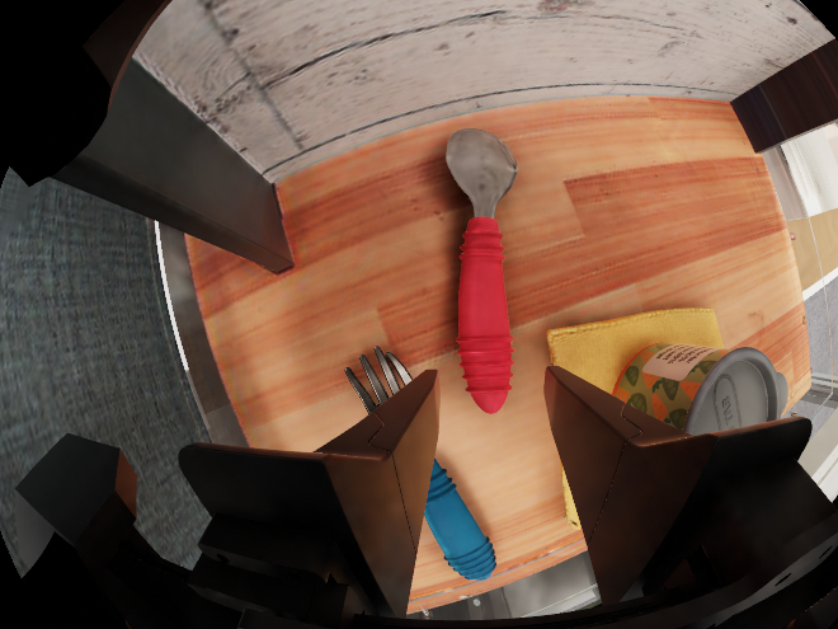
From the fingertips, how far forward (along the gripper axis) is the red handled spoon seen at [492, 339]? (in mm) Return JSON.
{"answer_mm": 33}
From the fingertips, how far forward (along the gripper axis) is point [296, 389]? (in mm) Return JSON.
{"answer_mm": 29}
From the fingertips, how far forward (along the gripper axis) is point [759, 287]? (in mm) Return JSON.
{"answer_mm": 77}
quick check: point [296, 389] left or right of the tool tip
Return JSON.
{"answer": "left"}
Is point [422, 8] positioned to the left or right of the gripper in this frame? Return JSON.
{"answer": "left"}
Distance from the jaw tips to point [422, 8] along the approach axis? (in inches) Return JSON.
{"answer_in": 0.4}
